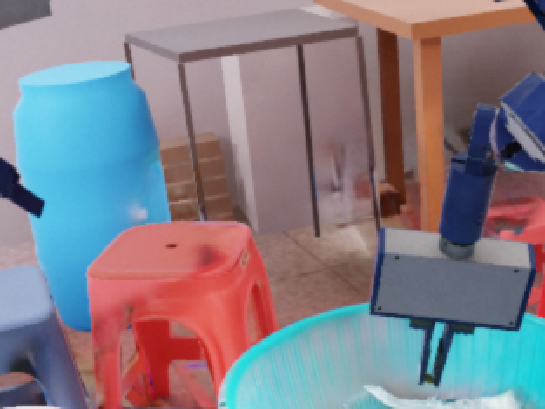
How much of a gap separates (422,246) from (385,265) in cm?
4.1

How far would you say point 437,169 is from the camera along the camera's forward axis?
2532 mm

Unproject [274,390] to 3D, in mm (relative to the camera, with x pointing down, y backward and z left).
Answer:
(232, -1198, -2)

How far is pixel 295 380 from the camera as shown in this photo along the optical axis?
48.32 inches

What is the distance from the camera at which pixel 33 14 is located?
0.697 meters

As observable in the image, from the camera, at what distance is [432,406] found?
1.207 metres

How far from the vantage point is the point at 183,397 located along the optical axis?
7.540ft

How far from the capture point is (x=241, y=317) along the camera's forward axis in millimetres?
1861

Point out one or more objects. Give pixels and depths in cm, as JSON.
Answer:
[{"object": "red plastic stool", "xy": [183, 282], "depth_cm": 181.5}, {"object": "white plastic bag", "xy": [500, 404], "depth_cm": 119.5}]

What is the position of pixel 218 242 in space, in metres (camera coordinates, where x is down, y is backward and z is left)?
(0.078, -1.957, 0.109)

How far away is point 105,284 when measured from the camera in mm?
1855

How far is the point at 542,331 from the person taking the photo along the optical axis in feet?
3.810

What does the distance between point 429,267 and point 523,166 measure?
0.273m
